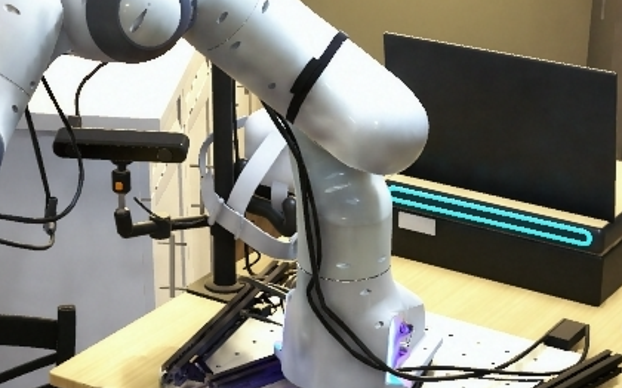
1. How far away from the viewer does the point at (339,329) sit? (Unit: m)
1.94 meters
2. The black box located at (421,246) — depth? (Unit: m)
2.43 meters
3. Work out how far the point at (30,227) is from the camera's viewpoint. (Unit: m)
3.34 meters
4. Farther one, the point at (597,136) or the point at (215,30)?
the point at (597,136)
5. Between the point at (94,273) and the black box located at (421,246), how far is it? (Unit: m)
1.12 meters
